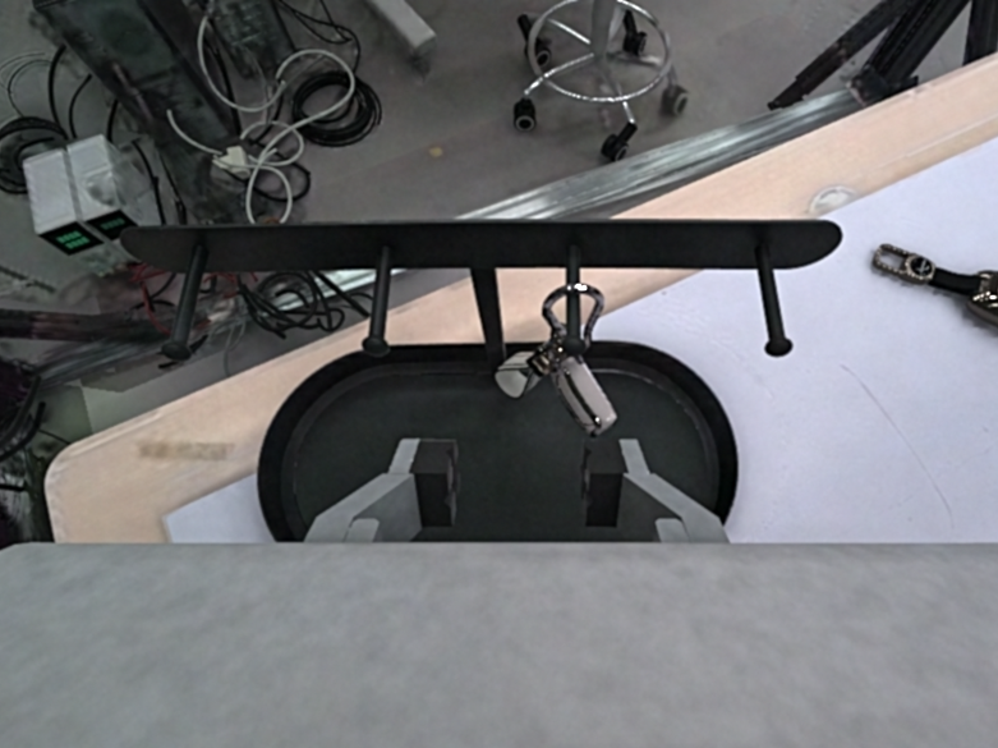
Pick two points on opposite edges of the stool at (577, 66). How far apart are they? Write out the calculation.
Physical size ~ 31.5 cm
Opposite edges: (524, 48), (650, 91)
Size in pixels = sqrt((650 - 524)**2 + (91 - 48)**2) = 133 px
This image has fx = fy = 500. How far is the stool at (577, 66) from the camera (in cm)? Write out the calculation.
Depth = focal length * physical size / size in pixels = 500 * 31.5 / 133 = 118.4 cm
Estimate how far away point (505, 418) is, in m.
0.34
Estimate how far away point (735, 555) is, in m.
0.09
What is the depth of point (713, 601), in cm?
7.8
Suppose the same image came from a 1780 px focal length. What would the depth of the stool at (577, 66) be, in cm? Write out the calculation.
Depth = focal length * physical size / size in pixels = 1780 * 31.5 / 133 = 421.6 cm
